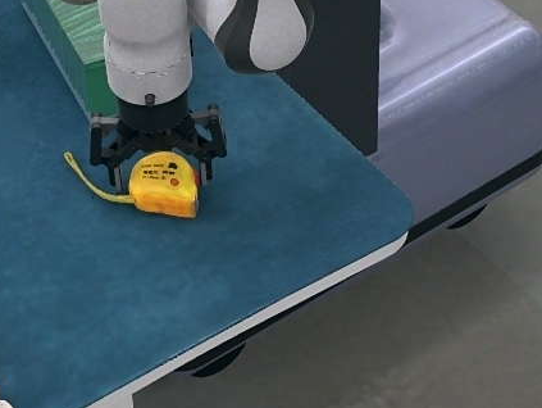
Of the spot at x=402, y=358 and the yellow tape measure at pixel x=171, y=187, which lies nearer to the camera? -> The yellow tape measure at pixel x=171, y=187 is in front.
Order the spot at x=300, y=344 and the spot at x=74, y=212 by distance to the camera: which is closest? -> The spot at x=74, y=212.
Report the point-to-point distance between the yellow tape measure at pixel x=171, y=187 and the spot at x=402, y=358. -> Around 0.90 metres, point to point.
What's the depth to the spot at x=306, y=325? -> The spot at x=306, y=325 sits about 3.01 metres away.
What distance separates the spot at x=456, y=131 from the camera? -> Its depth is about 2.85 metres.
Is it more than 2 metres from the camera to the spot at x=505, y=277? Return a boolean. -> true
Estimate the camera's range to the spot at x=258, y=126. -> The camera is 2.28 metres from the spot at x=258, y=126.
how far the spot at x=74, y=212 from the spot at x=456, y=131 -> 0.82 metres or so.
